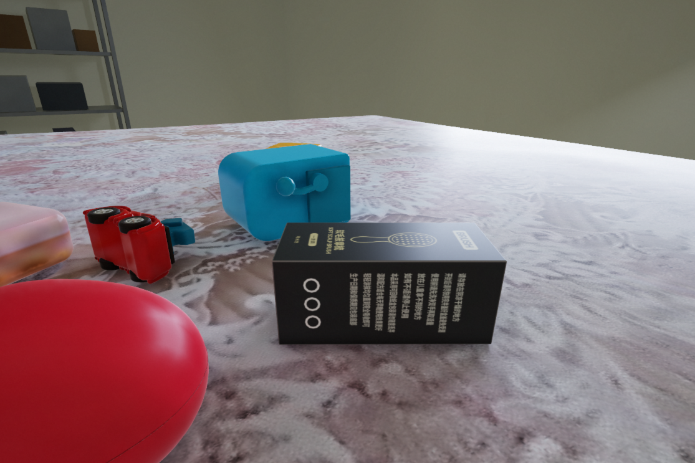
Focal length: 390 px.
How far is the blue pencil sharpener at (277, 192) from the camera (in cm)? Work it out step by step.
Actual span: about 8.6 cm
Edge pixels: (221, 199), (350, 185)
Span in the image = sqrt((350 - 221)^2 + (199 - 185)^2) = 130 px
Depth = focal length * actual span / span in the image = 390 * 8.6 / 130 = 25.8 cm
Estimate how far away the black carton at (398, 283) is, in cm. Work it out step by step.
Actual span: about 8.3 cm
Edge pixels: (273, 283), (502, 283)
Span in the image = 502 - 273 = 229 px
Depth = focal length * actual span / span in the image = 390 * 8.3 / 229 = 14.1 cm
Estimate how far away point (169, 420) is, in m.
0.09
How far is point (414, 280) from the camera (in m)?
0.14
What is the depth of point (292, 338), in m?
0.15
